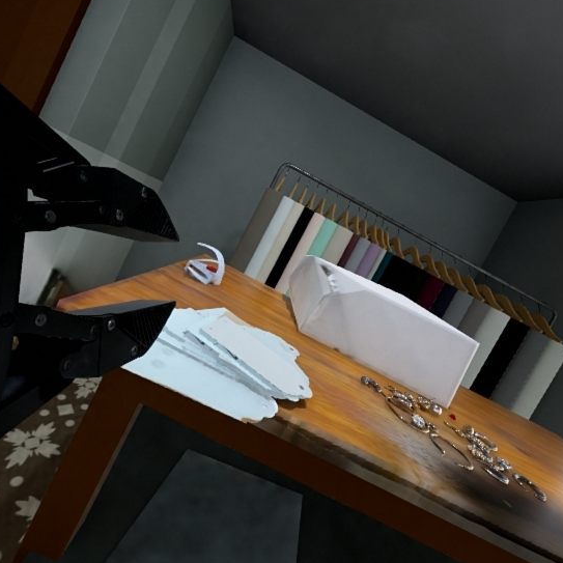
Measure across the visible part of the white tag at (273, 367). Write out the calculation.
Physical span ≈ 12.2 cm
Opposite edges: (212, 321), (311, 396)
Span in the image = √((311 - 212)² + (396 - 321)²) = 124 px
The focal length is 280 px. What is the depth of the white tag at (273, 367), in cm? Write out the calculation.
Depth = focal length × physical span / span in the image = 280 × 12.2 / 124 = 27.5 cm
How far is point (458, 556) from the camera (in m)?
0.33
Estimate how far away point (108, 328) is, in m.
0.12
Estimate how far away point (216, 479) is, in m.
0.52
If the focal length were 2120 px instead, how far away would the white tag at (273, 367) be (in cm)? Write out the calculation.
Depth = focal length × physical span / span in the image = 2120 × 12.2 / 124 = 208.6 cm
